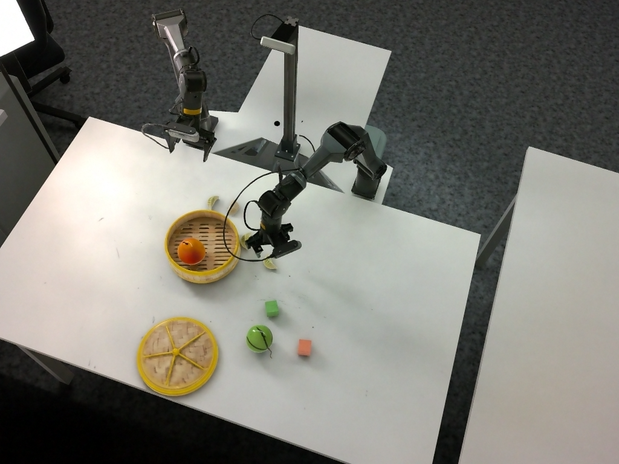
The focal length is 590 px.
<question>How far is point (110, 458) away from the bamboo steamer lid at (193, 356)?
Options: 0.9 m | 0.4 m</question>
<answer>0.9 m</answer>
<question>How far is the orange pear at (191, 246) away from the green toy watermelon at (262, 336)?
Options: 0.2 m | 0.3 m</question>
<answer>0.3 m</answer>
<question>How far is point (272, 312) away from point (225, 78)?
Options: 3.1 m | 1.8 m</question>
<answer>1.8 m</answer>
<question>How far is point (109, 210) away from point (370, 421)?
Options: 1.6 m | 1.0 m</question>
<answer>1.0 m</answer>
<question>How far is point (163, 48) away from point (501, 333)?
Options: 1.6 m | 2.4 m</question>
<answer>2.4 m</answer>
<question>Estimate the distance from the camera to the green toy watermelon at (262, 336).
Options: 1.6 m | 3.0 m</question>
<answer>1.6 m</answer>
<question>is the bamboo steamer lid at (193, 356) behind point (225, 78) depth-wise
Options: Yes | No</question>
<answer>No</answer>
